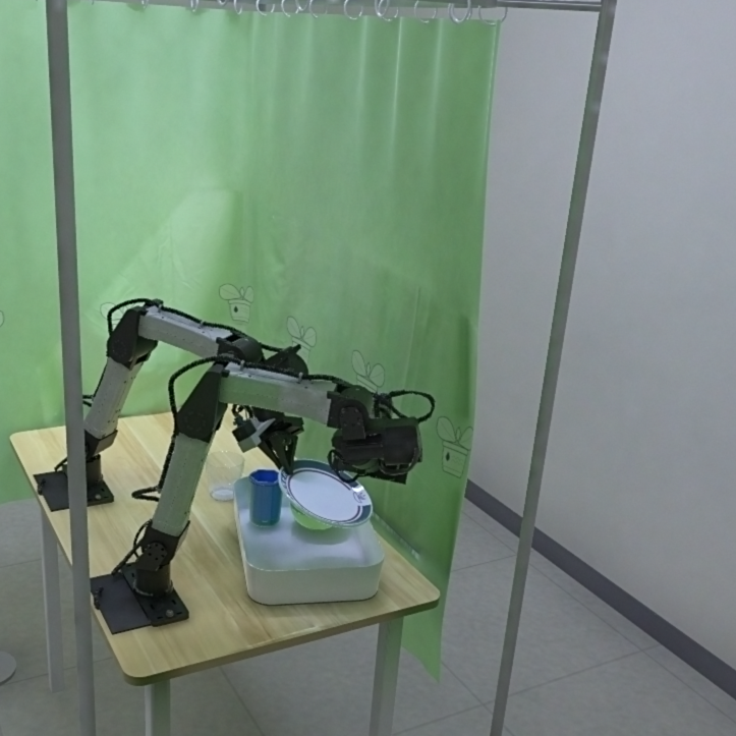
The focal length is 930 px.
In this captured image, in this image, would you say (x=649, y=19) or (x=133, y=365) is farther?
(x=649, y=19)

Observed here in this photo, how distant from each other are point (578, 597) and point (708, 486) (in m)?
0.656

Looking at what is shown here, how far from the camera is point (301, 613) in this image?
1648 mm

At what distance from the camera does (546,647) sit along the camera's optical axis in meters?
2.836

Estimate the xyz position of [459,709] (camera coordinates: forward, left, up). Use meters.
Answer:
(2.541, -0.250, -0.934)

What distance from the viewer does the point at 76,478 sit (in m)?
1.156

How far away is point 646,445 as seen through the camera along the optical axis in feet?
9.455

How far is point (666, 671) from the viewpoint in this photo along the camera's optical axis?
109.31 inches

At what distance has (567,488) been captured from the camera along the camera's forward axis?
321.6 cm

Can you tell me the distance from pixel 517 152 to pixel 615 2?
1.940m

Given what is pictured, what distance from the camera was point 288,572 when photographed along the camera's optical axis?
64.38 inches

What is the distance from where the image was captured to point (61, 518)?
6.206 ft

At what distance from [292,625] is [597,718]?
1312 mm

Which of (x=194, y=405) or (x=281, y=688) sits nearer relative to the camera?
(x=194, y=405)

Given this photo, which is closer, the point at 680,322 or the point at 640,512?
the point at 680,322

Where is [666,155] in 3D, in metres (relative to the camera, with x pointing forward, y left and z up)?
(2.705, -0.847, 0.605)

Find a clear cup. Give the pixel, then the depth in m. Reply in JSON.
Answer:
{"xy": [221, 475], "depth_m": 1.980}

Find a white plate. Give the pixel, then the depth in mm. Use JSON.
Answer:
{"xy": [328, 508], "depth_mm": 1705}

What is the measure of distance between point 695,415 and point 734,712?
0.834 meters
